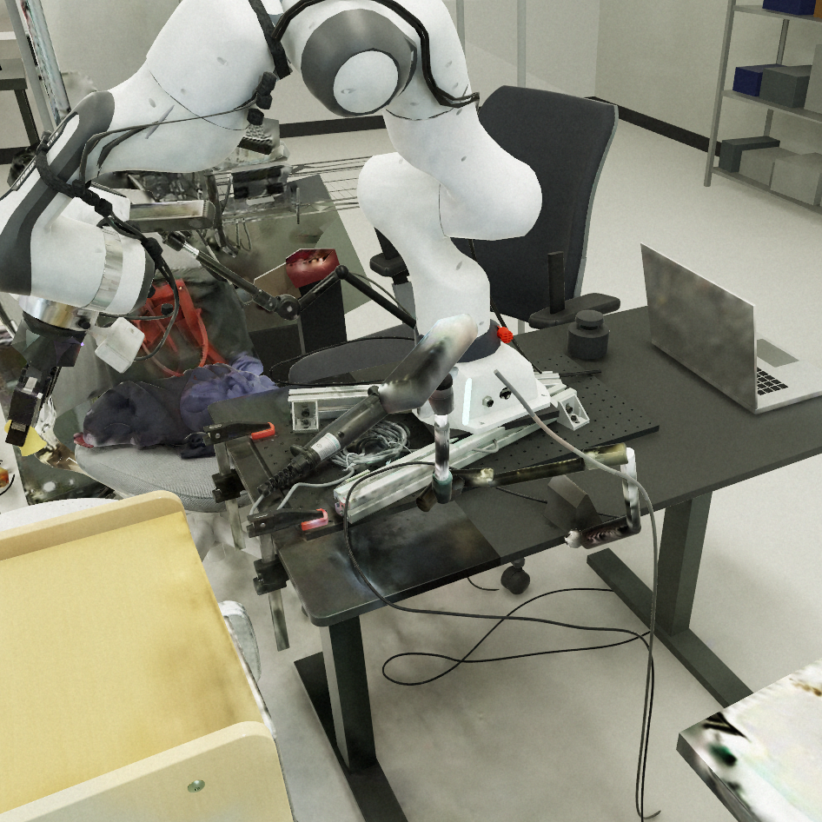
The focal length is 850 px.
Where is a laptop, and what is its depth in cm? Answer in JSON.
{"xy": [713, 320], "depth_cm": 144.6}
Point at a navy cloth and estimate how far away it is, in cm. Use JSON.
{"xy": [146, 414], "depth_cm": 180.2}
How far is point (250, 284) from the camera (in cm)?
145.7
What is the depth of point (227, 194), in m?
2.18
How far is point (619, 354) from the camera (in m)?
1.66
